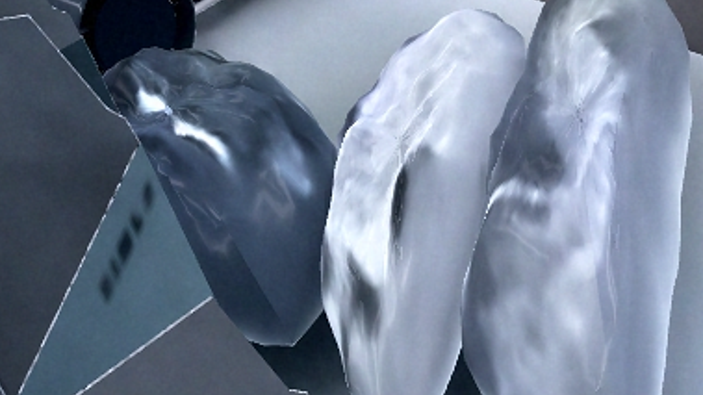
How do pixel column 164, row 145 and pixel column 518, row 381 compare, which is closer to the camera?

Pixel column 518, row 381

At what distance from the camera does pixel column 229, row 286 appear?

47.8 centimeters

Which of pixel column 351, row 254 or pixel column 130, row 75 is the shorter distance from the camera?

Pixel column 351, row 254

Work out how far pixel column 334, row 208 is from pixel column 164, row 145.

6.3 centimeters

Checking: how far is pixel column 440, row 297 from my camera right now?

46.5 centimeters

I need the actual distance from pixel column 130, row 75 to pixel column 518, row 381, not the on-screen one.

21.5 centimeters

